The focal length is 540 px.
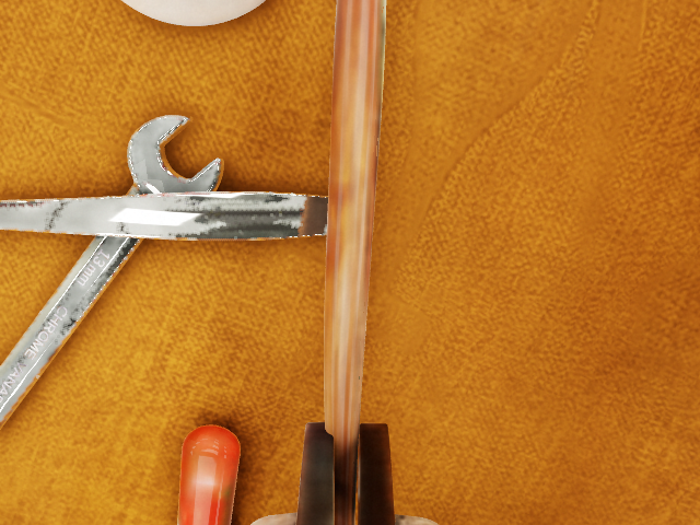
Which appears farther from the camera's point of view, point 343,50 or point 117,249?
point 117,249

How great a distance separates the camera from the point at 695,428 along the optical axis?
17.0cm

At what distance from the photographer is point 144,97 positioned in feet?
0.538

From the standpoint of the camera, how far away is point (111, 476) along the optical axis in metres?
0.179

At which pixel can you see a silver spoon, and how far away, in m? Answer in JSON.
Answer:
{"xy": [237, 211], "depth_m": 0.158}

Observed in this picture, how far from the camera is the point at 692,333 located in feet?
0.546

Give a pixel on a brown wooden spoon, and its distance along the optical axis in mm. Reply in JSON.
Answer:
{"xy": [358, 208], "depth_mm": 126}

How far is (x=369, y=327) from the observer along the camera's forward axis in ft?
0.561

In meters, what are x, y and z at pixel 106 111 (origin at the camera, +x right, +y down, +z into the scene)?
(-0.074, -0.046, 0.165)

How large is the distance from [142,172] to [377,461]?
0.105 m

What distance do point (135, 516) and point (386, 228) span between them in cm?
12.7

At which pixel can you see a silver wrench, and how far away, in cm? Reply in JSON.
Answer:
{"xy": [72, 304], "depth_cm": 16.6}

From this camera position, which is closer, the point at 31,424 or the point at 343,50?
the point at 343,50

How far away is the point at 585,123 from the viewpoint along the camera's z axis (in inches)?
6.31

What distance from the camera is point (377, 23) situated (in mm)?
122

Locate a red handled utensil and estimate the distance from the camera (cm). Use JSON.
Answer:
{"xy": [206, 462], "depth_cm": 16.5}

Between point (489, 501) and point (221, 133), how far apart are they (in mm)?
145

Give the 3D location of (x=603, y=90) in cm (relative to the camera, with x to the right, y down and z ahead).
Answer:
(7.4, -5.1, 15.9)

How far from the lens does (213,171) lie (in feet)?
0.525

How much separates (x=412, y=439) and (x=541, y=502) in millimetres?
47
